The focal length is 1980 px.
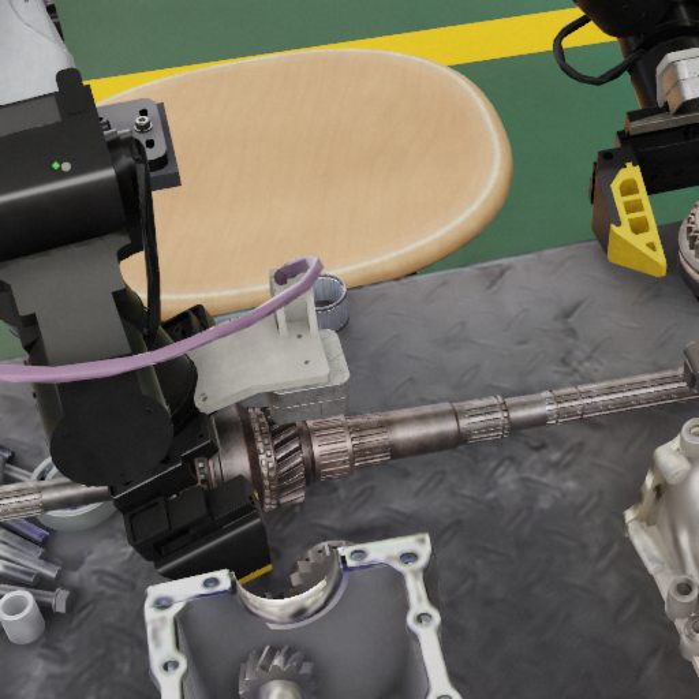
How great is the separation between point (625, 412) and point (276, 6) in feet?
5.418

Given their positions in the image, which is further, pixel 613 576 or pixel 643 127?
pixel 643 127

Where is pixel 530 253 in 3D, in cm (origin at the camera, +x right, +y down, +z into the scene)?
(11.1, -5.9, 121.7)

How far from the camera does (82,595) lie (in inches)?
41.43

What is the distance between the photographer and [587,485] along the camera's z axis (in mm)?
1076

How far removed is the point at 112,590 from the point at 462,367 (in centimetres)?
24.5

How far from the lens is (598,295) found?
118.4cm

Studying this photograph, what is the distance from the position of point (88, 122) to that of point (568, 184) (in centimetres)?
150.4

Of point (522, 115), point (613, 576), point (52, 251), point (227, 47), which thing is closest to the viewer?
point (52, 251)

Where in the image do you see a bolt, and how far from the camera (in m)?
[11,568], 1.059 m

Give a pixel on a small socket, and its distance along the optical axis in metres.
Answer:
(30, 620), 1.021 metres

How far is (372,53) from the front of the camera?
1.847m

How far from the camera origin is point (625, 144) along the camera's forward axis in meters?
1.198

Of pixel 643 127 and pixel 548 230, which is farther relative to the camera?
pixel 548 230

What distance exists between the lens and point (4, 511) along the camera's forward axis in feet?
3.395

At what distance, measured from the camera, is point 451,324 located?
117.8 cm

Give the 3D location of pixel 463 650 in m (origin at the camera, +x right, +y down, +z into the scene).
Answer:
(0.058, 0.153, 1.003)

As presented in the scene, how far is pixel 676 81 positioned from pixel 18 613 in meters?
0.467

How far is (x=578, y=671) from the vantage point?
987mm
